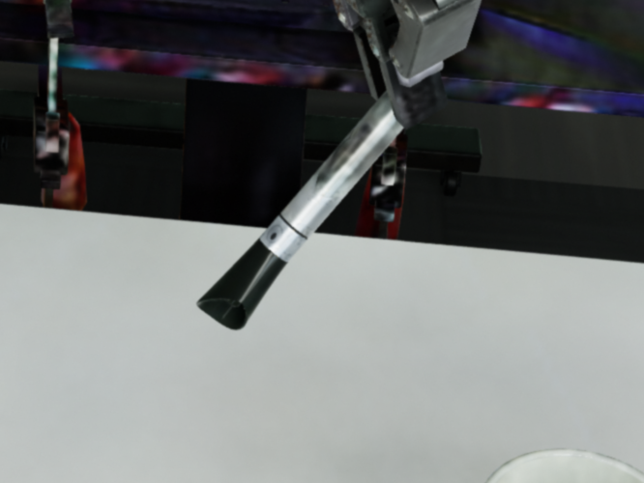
how far between the pen seen at (377, 125) and the spot at pixel (89, 342)
Give it in meters. Answer in JSON.
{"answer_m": 0.33}
Pick the nearer of the pen seen at (377, 125) and the spot at pixel (93, 255). Answer in JSON.
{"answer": "pen seen at (377, 125)"}
Which one is less deep in the scene, the spot at pixel (175, 132) or the spot at pixel (211, 190)? Answer in JSON.
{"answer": "spot at pixel (211, 190)"}
Can you measure the spot at pixel (50, 266) to the spot at pixel (211, 190)? Give it in meters. Answer in JSON.
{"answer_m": 0.26}
Can you tell if the spot at pixel (64, 51) is more than 2 m away from the camera? Answer in JSON.
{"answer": false}
Give me the depth of the spot at pixel (460, 148). Give it in meters. Answer in JSON.
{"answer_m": 2.54}
Is the gap between the camera and the spot at pixel (89, 342) smaller than 0.7 m? Answer in JSON.
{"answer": false}
For this image, determine the depth of the spot at pixel (50, 266). Give it in meters. Answer in JSON.
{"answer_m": 1.17}
